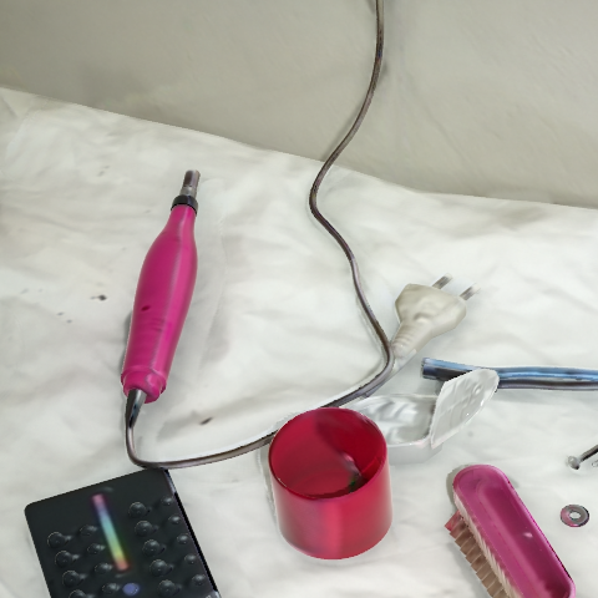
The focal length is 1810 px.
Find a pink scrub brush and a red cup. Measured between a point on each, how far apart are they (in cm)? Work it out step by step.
Pink scrub brush: pixel (511, 568), depth ≈ 80.6 cm
Red cup: pixel (336, 464), depth ≈ 86.3 cm
Gap across the image ≈ 9.0 cm
Depth gap = 86.3 - 80.6 = 5.7 cm
Total distance = √(gap across the image² + depth gap²) = √(9.0² + 5.7²) = 10.7 cm
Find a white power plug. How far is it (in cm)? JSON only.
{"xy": [424, 313], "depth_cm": 92.9}
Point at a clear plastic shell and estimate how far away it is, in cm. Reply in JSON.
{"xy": [440, 419], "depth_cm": 86.1}
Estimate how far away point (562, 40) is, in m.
0.95
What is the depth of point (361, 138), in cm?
106.6
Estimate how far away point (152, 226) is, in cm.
100.6
